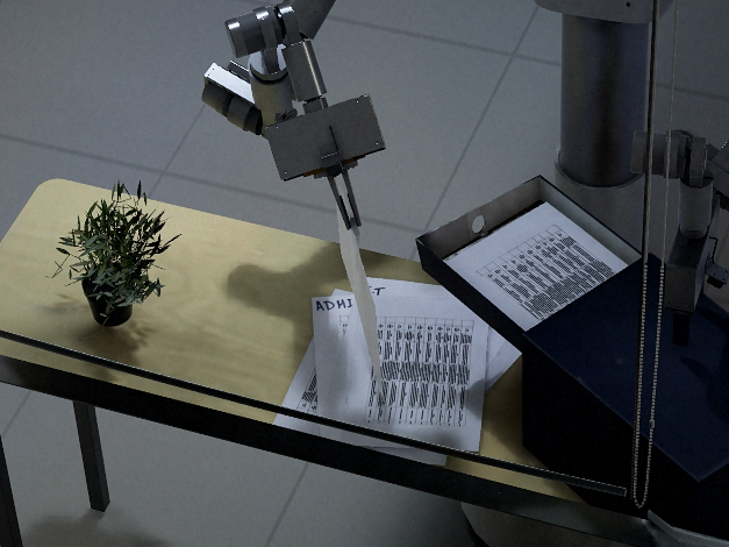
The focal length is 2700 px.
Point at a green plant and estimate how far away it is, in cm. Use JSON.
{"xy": [102, 278], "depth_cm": 433.1}
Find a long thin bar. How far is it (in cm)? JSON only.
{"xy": [608, 489], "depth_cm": 392.3}
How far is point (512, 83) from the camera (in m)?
5.983
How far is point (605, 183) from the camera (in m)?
4.453
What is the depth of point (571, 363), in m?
3.987
